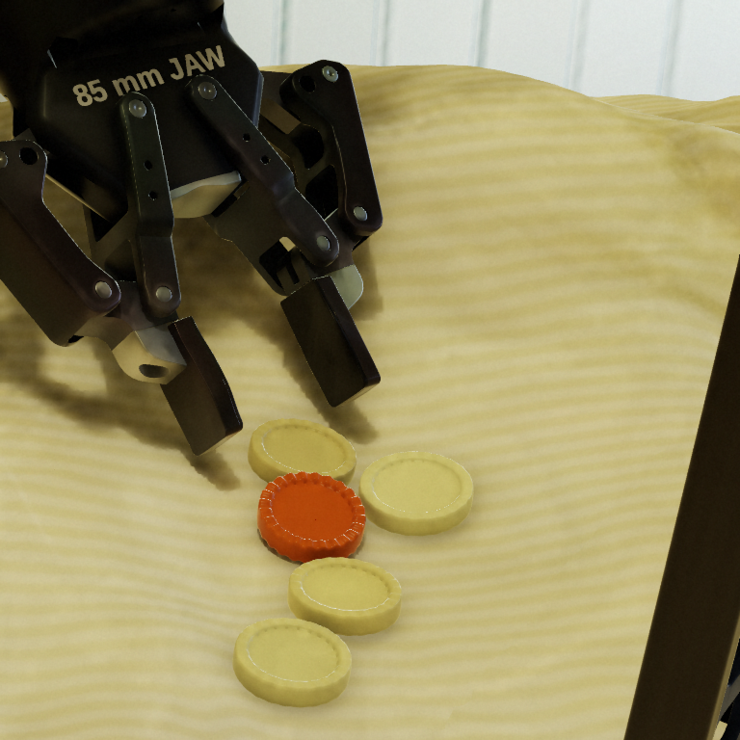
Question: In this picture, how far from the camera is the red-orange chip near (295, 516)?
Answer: 81cm

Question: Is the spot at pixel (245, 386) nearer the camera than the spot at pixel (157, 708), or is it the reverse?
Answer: The spot at pixel (157, 708)

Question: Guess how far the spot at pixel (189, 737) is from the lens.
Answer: 72cm

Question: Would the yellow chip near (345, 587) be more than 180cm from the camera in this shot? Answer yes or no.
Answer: No

